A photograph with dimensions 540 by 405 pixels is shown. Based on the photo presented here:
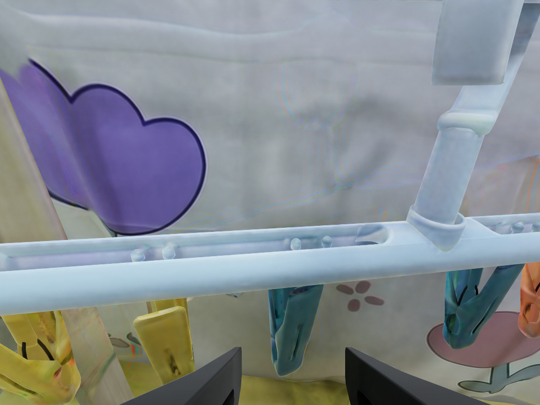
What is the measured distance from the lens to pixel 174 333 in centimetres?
8.7

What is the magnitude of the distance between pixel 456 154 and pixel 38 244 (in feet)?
0.470

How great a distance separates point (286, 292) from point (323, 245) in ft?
0.112

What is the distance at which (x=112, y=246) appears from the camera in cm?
8.8

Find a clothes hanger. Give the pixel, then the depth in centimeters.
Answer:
[40, 275], 7.1 centimeters

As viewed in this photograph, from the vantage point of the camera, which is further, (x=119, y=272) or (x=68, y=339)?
(x=68, y=339)

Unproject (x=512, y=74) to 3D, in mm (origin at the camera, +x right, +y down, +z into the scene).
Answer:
(88, -46, 80)

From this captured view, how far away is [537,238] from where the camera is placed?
0.090 m

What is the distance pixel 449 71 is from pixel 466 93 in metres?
0.042

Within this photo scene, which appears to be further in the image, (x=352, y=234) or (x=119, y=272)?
(x=352, y=234)

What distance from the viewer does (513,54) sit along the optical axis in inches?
3.11

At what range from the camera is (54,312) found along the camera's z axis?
102 millimetres

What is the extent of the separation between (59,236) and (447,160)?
0.646ft

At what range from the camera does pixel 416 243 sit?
8.4 cm

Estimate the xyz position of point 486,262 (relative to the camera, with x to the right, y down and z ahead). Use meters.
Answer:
(0.088, 0.025, 0.090)

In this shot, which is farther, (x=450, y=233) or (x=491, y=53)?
(x=450, y=233)

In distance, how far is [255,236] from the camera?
9.3 cm

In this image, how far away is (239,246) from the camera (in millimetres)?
95
